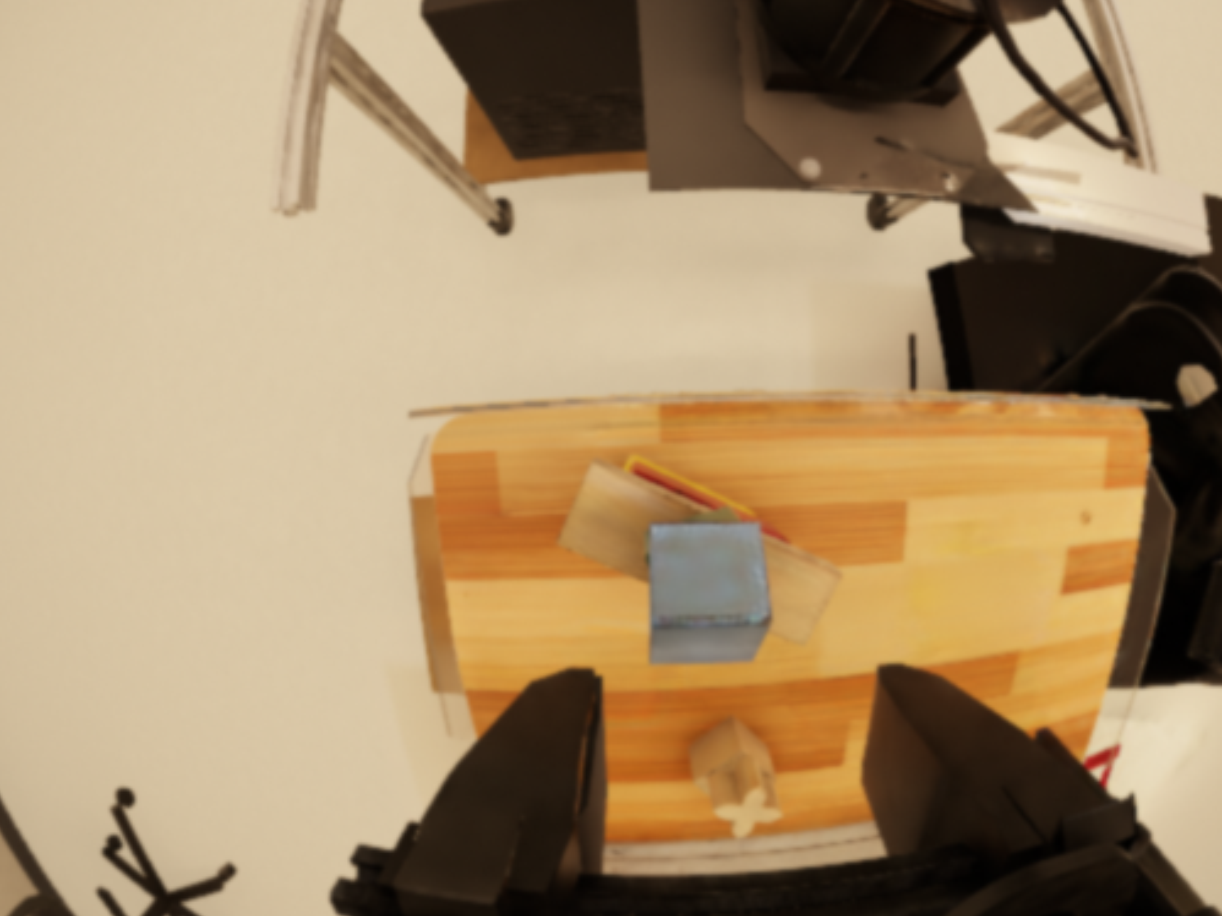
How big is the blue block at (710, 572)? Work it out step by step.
True size ≈ 3.8 cm
Edge pixels: (710, 521), (710, 663)
Size in pixels = 663 − 521 = 142 px
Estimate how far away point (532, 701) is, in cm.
7.8
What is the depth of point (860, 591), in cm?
26.3
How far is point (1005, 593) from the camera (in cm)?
26.5
